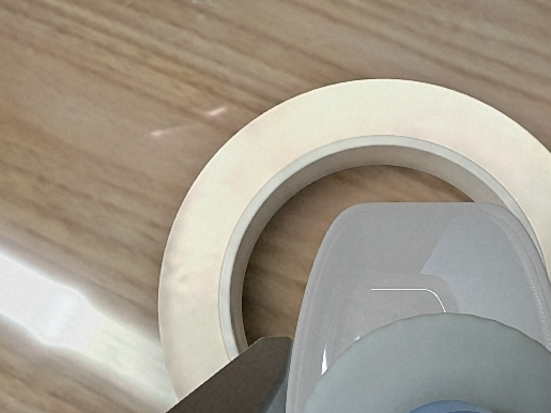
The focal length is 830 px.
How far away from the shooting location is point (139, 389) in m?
0.238

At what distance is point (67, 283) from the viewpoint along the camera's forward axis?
245mm

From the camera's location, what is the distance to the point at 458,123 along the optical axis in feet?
0.716

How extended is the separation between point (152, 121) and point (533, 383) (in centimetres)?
19.8

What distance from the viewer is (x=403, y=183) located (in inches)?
9.50

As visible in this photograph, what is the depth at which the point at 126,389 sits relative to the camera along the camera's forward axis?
238 millimetres

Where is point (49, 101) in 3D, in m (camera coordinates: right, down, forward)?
(-0.068, -0.032, 0.255)

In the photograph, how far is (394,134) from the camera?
21.9cm

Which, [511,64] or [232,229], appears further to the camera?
[511,64]

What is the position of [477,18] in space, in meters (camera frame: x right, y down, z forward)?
(0.062, -0.057, 0.248)

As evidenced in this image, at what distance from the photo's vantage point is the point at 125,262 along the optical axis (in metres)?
0.245

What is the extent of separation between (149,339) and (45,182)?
2.21 inches

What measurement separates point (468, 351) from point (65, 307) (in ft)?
0.632

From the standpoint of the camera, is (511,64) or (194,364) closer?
(194,364)

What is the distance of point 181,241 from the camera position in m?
0.219

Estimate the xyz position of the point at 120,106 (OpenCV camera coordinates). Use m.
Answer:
(-0.046, -0.030, 0.253)

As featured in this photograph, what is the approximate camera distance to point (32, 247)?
24.8 cm

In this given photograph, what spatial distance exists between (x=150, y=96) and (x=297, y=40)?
0.048 metres

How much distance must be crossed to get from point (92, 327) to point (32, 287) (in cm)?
2.1
